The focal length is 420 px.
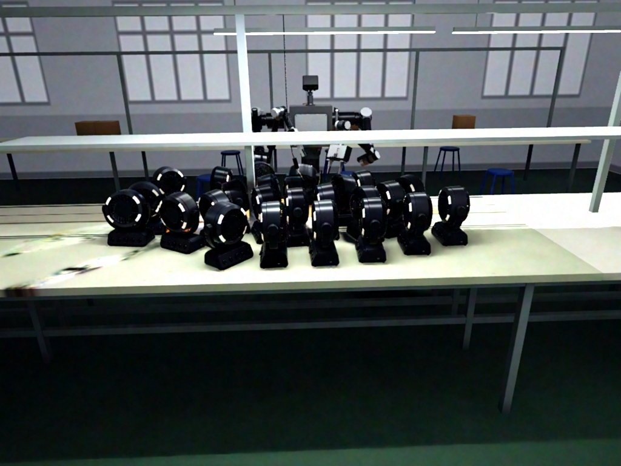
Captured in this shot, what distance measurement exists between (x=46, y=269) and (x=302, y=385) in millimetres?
1339

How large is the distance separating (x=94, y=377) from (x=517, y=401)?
7.288ft

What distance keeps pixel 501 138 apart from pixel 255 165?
1379 mm

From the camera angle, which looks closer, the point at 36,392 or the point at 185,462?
the point at 185,462

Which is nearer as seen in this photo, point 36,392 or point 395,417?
point 395,417

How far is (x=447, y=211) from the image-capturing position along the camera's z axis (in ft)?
6.486

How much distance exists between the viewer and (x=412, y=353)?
2.442 meters

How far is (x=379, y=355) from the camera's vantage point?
2430 millimetres

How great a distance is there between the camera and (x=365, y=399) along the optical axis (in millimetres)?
2098

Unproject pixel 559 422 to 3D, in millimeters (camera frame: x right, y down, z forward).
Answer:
(1162, 885, 1945)

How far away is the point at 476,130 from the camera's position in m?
2.203

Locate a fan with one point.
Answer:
[228,234]

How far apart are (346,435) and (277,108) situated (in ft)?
5.908

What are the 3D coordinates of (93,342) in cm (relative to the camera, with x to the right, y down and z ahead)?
(-134.7, 67.8, 258.1)

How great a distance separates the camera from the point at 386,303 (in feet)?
8.498

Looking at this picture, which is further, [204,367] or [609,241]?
[204,367]

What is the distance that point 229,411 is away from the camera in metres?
2.033

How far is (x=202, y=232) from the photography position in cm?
205.3
